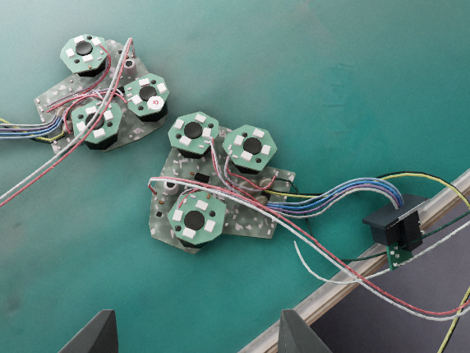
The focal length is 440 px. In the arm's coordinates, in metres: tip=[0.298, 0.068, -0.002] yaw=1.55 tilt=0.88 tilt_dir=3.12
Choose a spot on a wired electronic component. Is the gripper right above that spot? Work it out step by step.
Wired electronic component: pixel (390, 225)
Going straight down, the gripper lands at: (200, 343)
Offset right in the picture ≈ 0.067 m
Offset up in the picture ≈ 0.037 m
Picture right, in the arm's axes = (cos(yaw), sin(yaw)) = (cos(1.55), sin(1.55)) = (0.021, 1.000)
Picture up, in the arm's axes = (-sin(yaw), cos(yaw)) = (-1.000, 0.021)
Move = offset right · picture right + offset up · picture up = 0.067 · (0.021, 1.000) + 0.037 · (-1.000, 0.021) = (-0.036, 0.068) m
Goal = tip + move = (0.298, 0.068) + (-0.036, 0.068) = (0.262, 0.136) m
Length of the move = √((-0.036)² + 0.068²) = 0.077 m
Lined up (within 0.02 m)? 0.077 ≥ 0.02, so no
